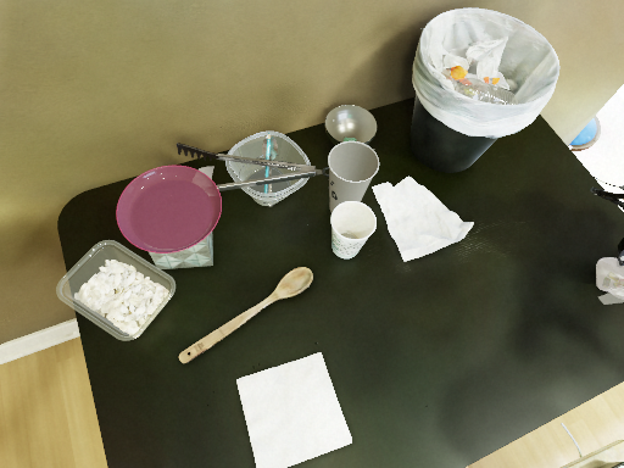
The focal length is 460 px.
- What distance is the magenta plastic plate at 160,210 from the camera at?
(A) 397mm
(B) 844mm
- (B) 844mm
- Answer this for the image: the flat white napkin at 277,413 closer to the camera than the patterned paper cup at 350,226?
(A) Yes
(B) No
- (A) Yes
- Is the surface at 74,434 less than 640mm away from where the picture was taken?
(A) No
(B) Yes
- (A) No
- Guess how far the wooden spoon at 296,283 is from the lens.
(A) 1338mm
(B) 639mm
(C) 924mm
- (C) 924mm
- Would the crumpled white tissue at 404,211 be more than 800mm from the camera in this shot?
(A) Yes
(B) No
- (A) Yes
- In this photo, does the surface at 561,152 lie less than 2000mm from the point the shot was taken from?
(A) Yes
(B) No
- (A) Yes
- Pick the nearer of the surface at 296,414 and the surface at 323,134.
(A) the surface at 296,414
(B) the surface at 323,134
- (A) the surface at 296,414
